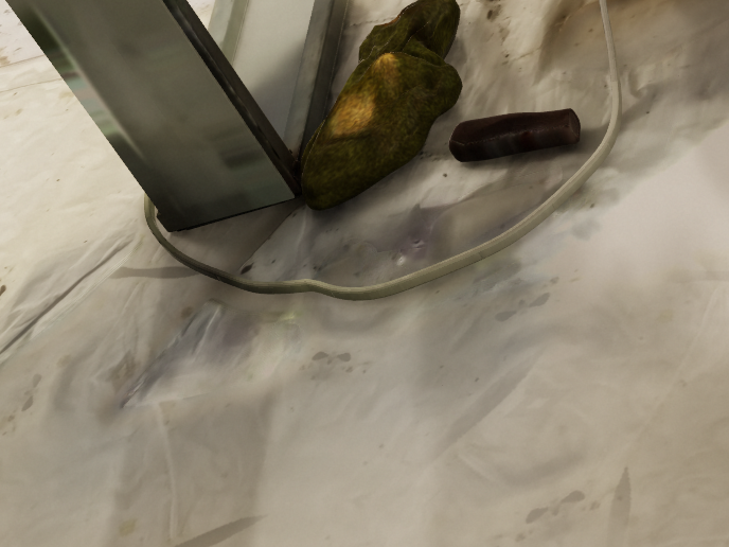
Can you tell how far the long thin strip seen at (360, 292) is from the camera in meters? 1.78 metres
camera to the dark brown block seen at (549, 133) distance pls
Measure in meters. 1.79 metres
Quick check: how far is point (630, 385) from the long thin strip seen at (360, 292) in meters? 0.26 metres
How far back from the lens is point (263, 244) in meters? 1.90 metres
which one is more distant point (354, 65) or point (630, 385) Point (354, 65)
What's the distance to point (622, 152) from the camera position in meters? 1.76 metres
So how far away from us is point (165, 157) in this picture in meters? 1.90 metres
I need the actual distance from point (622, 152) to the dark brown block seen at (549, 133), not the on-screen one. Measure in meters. 0.06 metres
